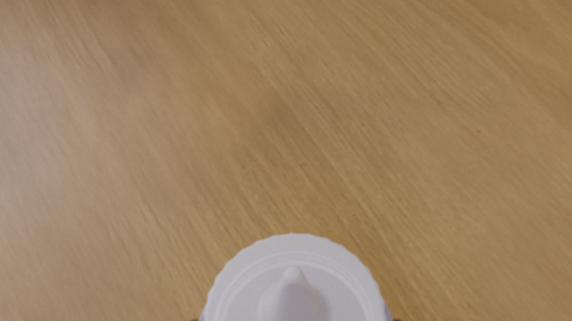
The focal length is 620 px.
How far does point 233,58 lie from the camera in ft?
1.34

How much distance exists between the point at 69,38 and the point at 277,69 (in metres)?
0.14

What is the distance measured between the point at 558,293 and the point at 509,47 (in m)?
0.17

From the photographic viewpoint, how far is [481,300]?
31.3 cm

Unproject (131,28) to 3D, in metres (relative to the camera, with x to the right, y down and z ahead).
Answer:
(-0.104, -0.090, 0.426)

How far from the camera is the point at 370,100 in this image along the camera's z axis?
0.39 meters

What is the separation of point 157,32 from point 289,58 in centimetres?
9.3

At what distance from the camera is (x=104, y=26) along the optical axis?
42.7cm

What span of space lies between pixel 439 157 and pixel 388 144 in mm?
30

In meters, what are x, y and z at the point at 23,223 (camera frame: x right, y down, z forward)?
(-0.145, 0.035, 0.349)

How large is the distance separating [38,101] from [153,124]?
7.7 centimetres

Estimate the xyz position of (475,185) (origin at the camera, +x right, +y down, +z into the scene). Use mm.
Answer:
(108, 14, 349)

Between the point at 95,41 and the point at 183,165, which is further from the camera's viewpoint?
the point at 95,41

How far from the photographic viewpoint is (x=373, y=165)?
1.178 feet

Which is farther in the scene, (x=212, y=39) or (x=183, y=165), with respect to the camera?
(x=212, y=39)

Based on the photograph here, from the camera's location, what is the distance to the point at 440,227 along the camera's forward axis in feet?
1.10

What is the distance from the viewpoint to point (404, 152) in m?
0.36

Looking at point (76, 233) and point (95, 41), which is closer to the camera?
point (76, 233)

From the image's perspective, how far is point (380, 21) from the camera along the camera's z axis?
1.378 feet

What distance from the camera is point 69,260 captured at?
33.6 cm

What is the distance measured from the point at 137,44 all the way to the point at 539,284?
0.29m
